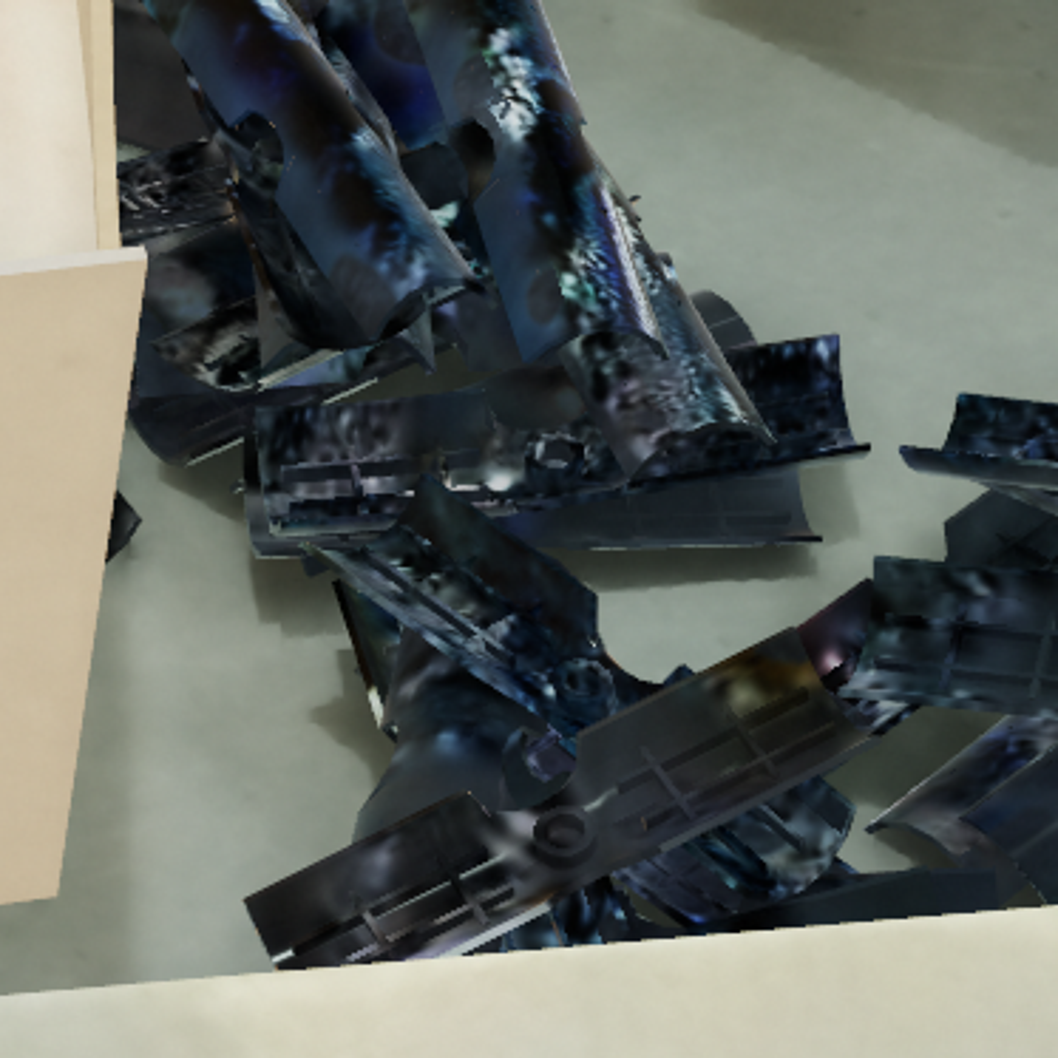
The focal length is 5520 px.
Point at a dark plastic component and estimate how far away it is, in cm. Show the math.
Pixel: (727, 736)
Edges: (272, 965), (827, 690)
Size in the image = sqrt((827 - 272)**2 + (965 - 690)**2) = 619 px
True size ~ 11.8 cm
Distance from the camera = focal length * true size / size in the image = 5520 * 11.8 / 619 = 105.2 cm
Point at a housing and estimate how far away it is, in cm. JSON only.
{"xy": [435, 537], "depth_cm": 109.9}
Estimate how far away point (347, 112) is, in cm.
114.5
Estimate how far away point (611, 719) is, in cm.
103.7
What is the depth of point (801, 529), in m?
1.155
